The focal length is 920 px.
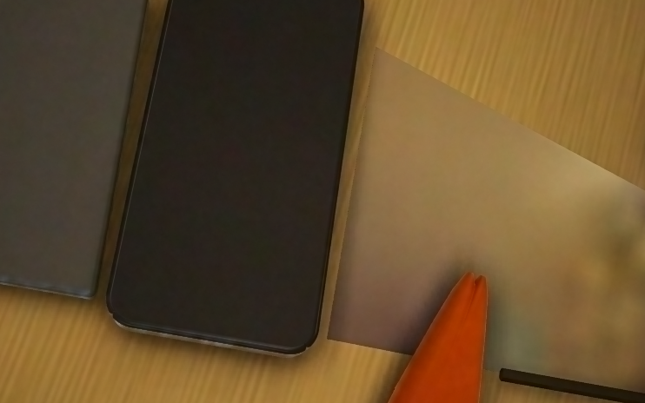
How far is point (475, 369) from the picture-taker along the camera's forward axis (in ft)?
0.83

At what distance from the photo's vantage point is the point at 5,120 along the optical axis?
0.26 m

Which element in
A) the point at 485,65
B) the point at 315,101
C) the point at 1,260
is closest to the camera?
the point at 1,260

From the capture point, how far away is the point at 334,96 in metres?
0.27

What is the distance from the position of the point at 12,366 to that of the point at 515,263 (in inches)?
5.89

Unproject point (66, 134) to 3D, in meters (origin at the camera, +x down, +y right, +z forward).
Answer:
(-0.019, -0.074, 0.262)

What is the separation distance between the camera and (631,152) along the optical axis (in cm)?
29.5

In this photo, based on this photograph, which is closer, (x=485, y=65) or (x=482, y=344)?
(x=482, y=344)

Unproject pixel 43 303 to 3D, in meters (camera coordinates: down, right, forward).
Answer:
(0.029, -0.079, 0.257)

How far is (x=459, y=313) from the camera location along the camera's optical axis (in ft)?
0.84

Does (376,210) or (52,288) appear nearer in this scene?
(52,288)

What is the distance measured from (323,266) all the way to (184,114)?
0.06 meters

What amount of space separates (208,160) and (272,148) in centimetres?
1.9

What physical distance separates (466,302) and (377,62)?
0.272 feet

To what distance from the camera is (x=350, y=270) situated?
0.892 feet

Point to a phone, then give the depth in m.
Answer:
(229, 202), 0.259 m

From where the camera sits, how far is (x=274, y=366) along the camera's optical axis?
26.2cm

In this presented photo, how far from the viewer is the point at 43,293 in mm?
258
